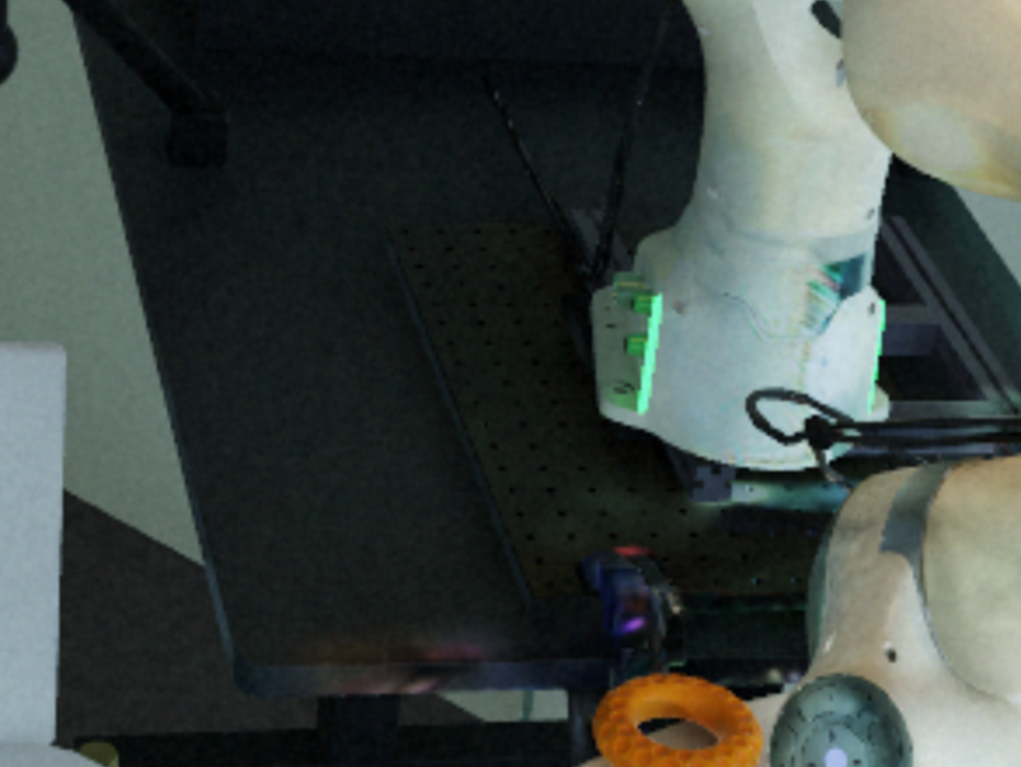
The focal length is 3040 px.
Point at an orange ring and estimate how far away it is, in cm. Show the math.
Pixel: (695, 699)
Edges: (596, 717), (759, 750)
Apparent size = √((759 - 596)² + (750 - 717)²) = 166 px
Real size ≈ 8.6 cm
Depth = focal length · real size / apparent size = 3040 · 8.6 / 166 = 157.5 cm
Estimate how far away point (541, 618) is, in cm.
175.8
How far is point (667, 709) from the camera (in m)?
1.61
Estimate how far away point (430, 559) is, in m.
1.79
